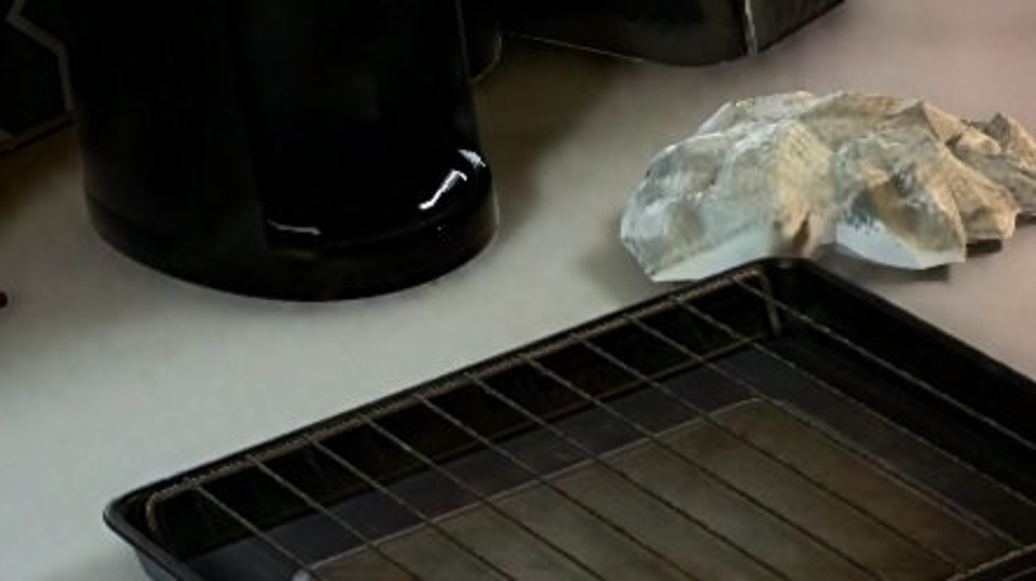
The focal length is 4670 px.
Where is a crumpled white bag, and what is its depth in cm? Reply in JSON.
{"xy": [786, 148], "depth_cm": 173.1}
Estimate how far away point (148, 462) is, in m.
1.675
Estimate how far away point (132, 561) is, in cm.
161.1
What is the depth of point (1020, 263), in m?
1.729
